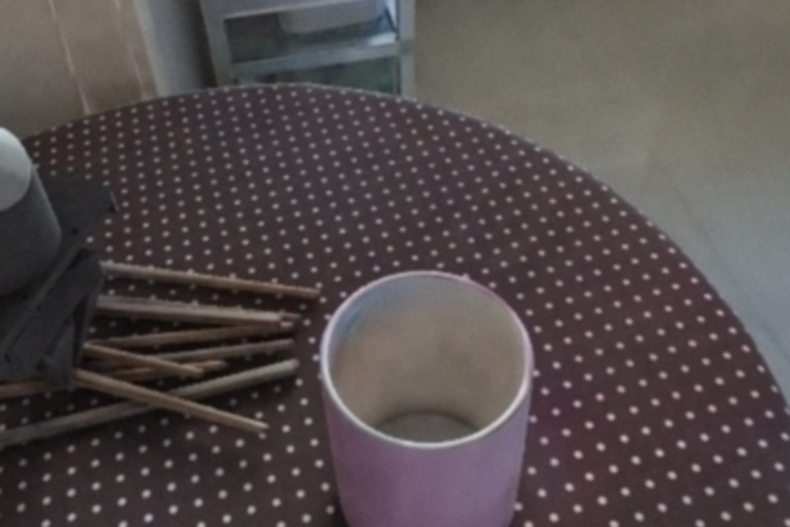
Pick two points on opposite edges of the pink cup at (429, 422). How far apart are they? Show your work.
Actual span ≈ 7.7 cm
Opposite edges: (330, 436), (528, 409)
Apparent span = √((528 - 330)² + (436 - 409)²) = 200 px
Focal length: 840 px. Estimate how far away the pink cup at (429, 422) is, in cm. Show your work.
Depth = focal length × actual span / apparent span = 840 × 7.7 / 200 = 32.3 cm
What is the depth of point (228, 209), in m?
0.546
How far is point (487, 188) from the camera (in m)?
0.539
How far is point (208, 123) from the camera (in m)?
0.613
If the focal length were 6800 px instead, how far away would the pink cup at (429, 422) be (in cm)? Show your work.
Depth = focal length × actual span / apparent span = 6800 × 7.7 / 200 = 261.8 cm
